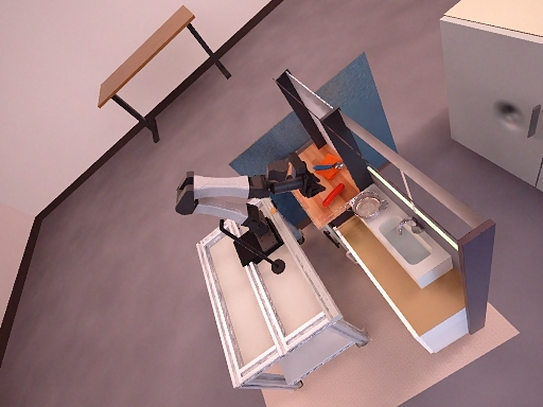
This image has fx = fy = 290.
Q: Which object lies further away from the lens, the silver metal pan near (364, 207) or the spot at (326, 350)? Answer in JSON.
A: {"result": "spot at (326, 350)"}
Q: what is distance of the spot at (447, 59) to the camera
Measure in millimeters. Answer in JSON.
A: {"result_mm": 1118}
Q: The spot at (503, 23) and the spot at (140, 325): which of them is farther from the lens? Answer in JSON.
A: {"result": "spot at (140, 325)"}
